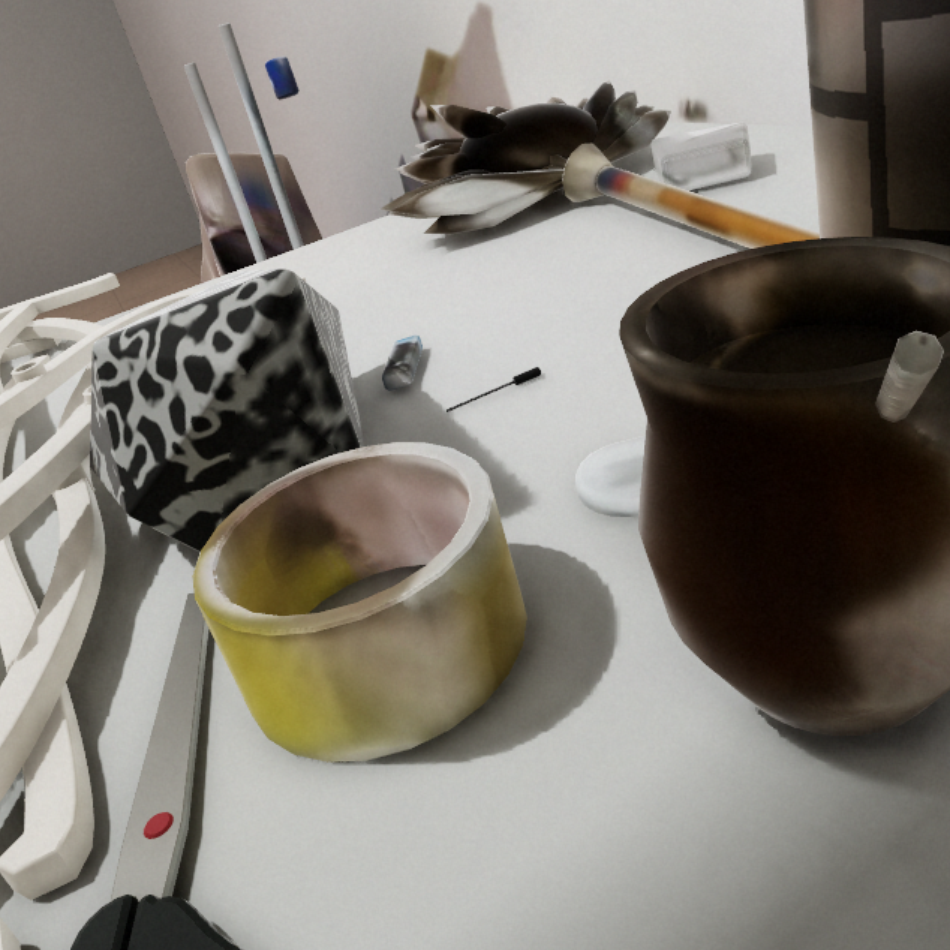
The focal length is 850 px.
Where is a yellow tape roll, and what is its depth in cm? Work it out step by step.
Pixel: (462, 637)
Edges: (229, 669), (504, 535)
Span in pixels = sqrt((504 - 229)**2 + (669 - 535)**2) = 306 px
Actual span ~ 8.4 cm
Depth = focal length * actual span / span in pixels = 850 * 8.4 / 306 = 23.3 cm
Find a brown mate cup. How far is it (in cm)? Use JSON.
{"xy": [886, 525], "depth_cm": 16.2}
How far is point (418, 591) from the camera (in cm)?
21.7
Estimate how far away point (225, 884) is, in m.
0.209
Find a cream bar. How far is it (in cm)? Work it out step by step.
Pixel: (59, 830)
Edges: (24, 785), (92, 803)
Span in pixels = sqrt((92 - 24)**2 + (803 - 785)**2) = 70 px
Actual span ~ 2.0 cm
Depth = focal length * actual span / span in pixels = 850 * 2.0 / 70 = 24.3 cm
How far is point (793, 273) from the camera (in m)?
0.213
